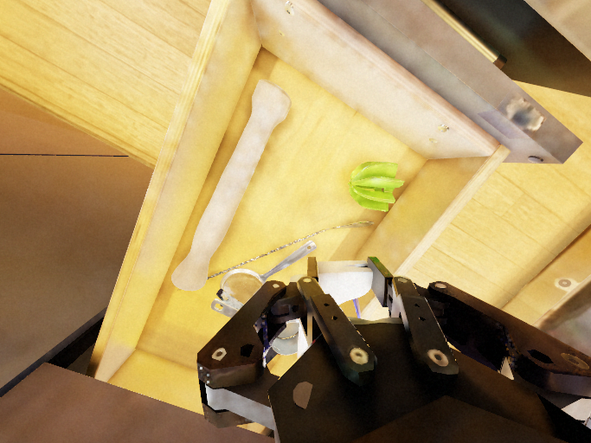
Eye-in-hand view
The depth at the rolling pin at column 274, row 112 is 21 cm.
The camera is separated from the bar spoon at column 350, row 226 by 28 cm.
Measured point to point, the rolling pin at column 274, row 112 and the bar spoon at column 350, row 226 are 17 cm apart.
As for the spot at column 295, row 259 and the spot at column 459, row 270, the farther away is the spot at column 459, row 270.
The camera sees the spot at column 258, row 172 at a depth of 26 cm.
From the spot at column 465, row 270 to the spot at column 43, row 272 it is 143 cm.
Looking at the spot at column 43, row 272 and the spot at column 256, row 41, the camera sits closer to the spot at column 256, row 41.
The distance of the spot at column 459, row 270 from the spot at column 452, row 189 is about 109 cm.
